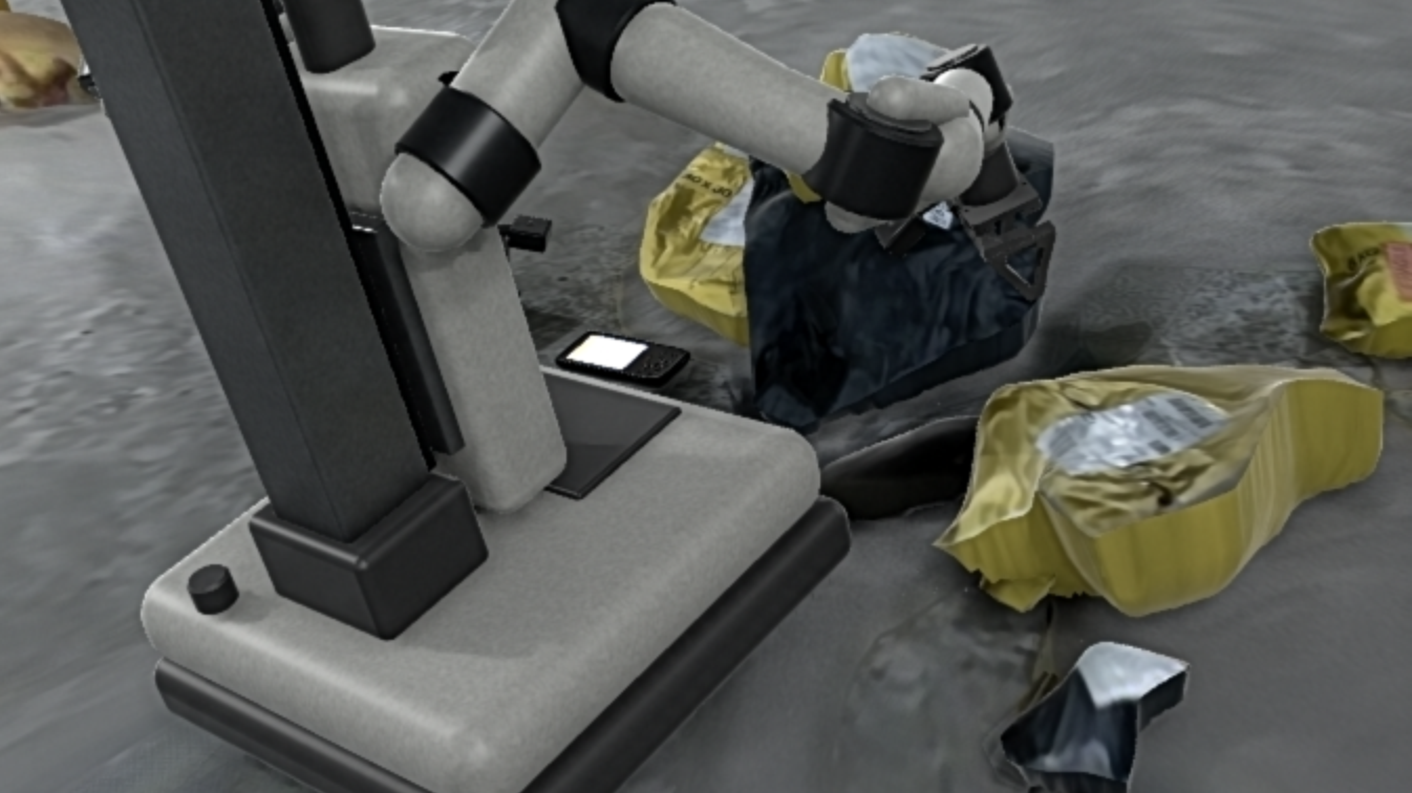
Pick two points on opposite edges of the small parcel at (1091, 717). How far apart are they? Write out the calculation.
True size ≈ 13.5 cm
Edges: (1051, 791), (1131, 646)
Apparent size = √((1131 − 1051)² + (791 − 646)²) = 166 px
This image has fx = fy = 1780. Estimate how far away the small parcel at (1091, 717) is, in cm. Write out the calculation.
Distance from the camera = focal length × true size / apparent size = 1780 × 13.5 / 166 = 144.8 cm
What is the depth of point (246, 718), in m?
1.585
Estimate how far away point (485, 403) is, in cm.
149.0
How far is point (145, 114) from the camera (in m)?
1.285
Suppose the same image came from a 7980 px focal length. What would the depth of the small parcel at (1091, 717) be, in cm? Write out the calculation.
Distance from the camera = focal length × true size / apparent size = 7980 × 13.5 / 166 = 649.0 cm
